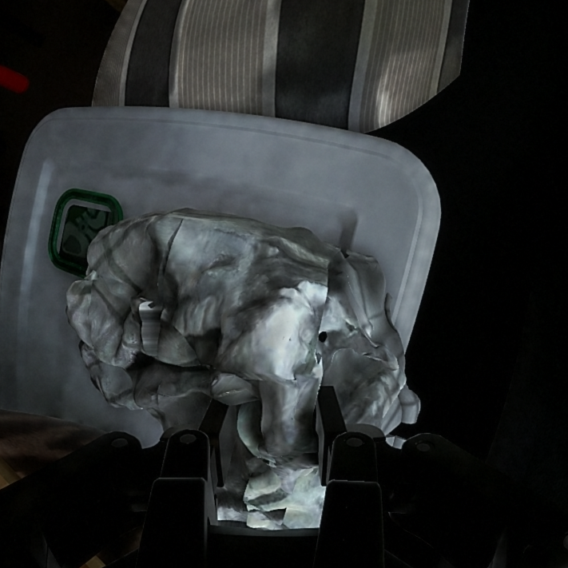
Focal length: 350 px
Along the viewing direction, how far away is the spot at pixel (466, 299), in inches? roughly 12.9 inches
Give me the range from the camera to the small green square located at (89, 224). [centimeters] roughly 27.9 centimeters
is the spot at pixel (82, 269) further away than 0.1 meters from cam yep
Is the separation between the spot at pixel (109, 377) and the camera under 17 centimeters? nope
